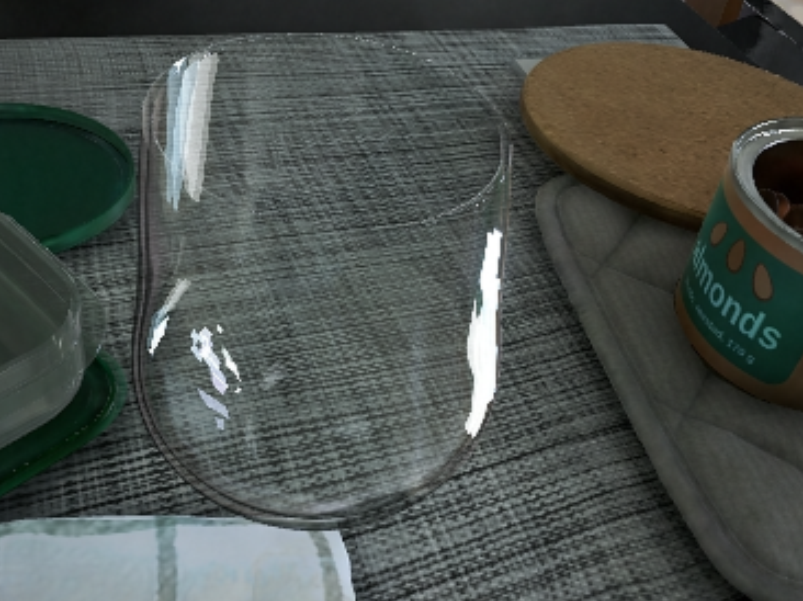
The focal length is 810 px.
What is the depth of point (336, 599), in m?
0.19
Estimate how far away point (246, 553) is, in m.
0.20
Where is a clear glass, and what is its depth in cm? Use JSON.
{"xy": [387, 270], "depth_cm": 14.4}
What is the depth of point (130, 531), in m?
0.19
